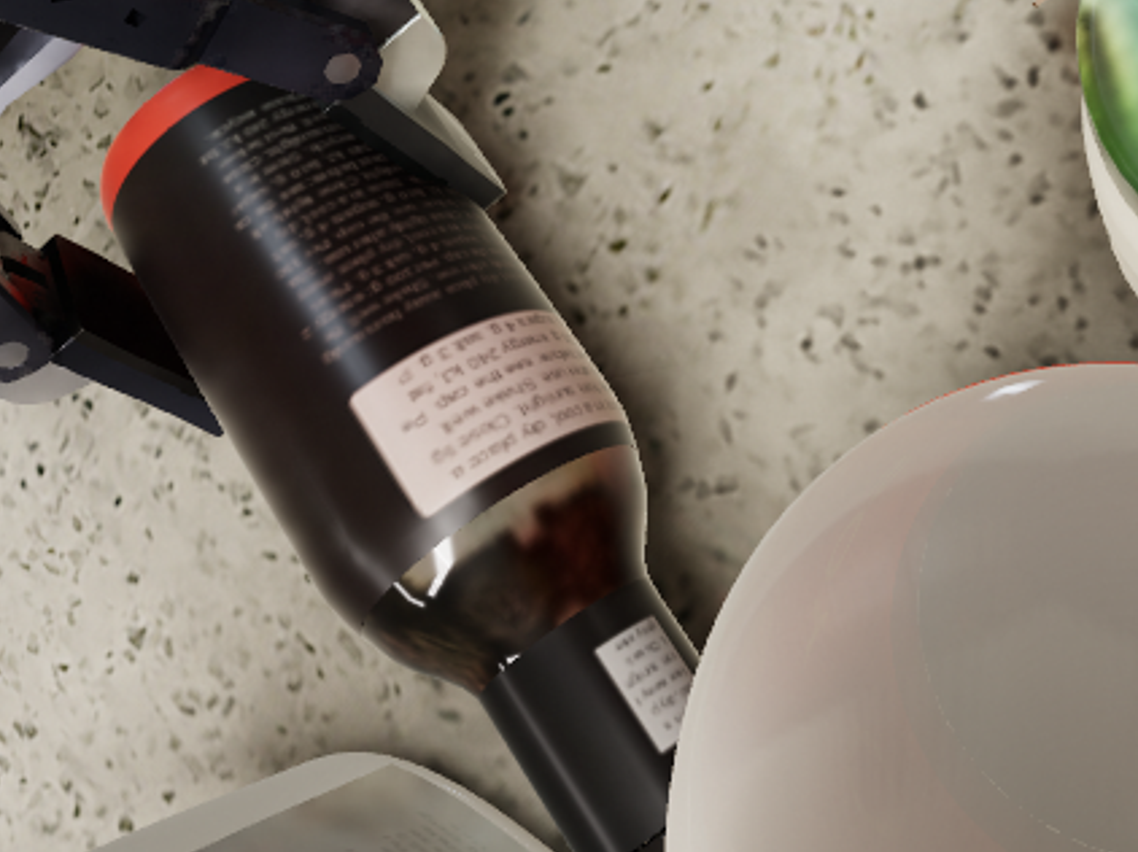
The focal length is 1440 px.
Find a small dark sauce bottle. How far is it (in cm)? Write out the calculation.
Location: (529, 572)
Edges: (291, 544), (579, 343)
Size in the image = sqrt((579 - 291)^2 + (544 - 343)^2) = 351 px
Real size: about 5.0 cm
Distance from the camera = focal length * real size / size in the image = 1440 * 5.0 / 351 = 20.5 cm
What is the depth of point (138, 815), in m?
0.28
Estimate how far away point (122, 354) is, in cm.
21.5
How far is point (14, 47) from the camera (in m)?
0.18
